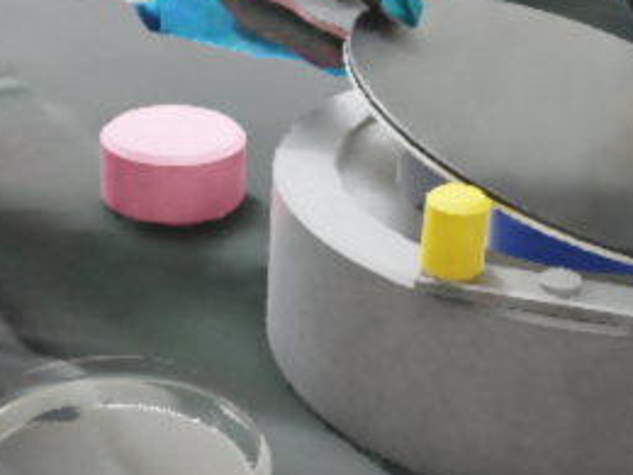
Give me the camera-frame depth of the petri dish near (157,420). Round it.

Approximately 45 centimeters.

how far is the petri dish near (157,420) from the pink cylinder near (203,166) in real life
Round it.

Approximately 15 centimeters.

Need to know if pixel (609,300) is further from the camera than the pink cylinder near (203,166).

No.

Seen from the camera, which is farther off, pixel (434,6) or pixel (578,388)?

Pixel (434,6).

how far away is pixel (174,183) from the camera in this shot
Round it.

Approximately 57 centimeters.

